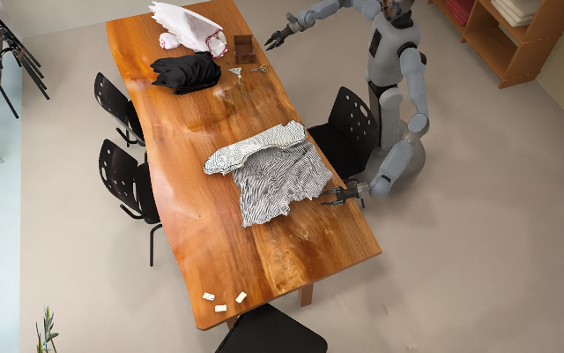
The distance from the camera to the chair located at column 333, row 135 comes out to 3.02 metres.
The wooden box located at column 242, row 56 lies at roughly 2.94 metres from the camera.
The black garment located at column 197, row 78 lies at roughly 2.78 metres from the camera.
As far as I can tell, the white cloth located at column 193, row 23 is 2.97 metres from the camera.
The z-distance from the camera to the surface at column 433, row 206 is 3.24 metres.
Measured from the camera, the surface at column 189, row 141 is 2.62 metres away.
